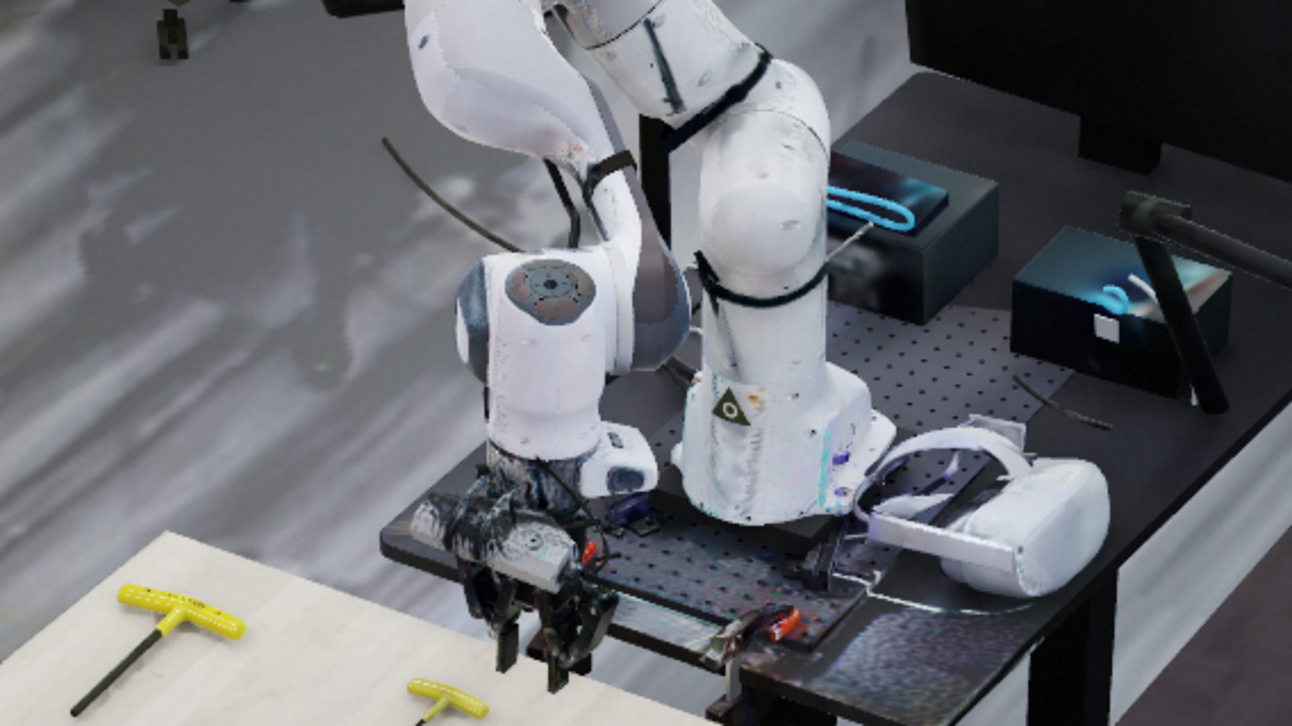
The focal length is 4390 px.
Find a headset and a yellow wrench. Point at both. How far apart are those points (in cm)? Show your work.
Headset: at (983, 540), depth ≈ 390.7 cm
Yellow wrench: at (205, 613), depth ≈ 397.3 cm
Gap across the image ≈ 70.3 cm
Depth gap = 397.3 − 390.7 = 6.6 cm
Straight-line distance = √(gap across the image² + depth gap²) = √(70.3² + 6.6²) = 70.6 cm
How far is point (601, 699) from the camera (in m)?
3.896
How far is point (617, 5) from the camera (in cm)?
368.2
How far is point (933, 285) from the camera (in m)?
4.314
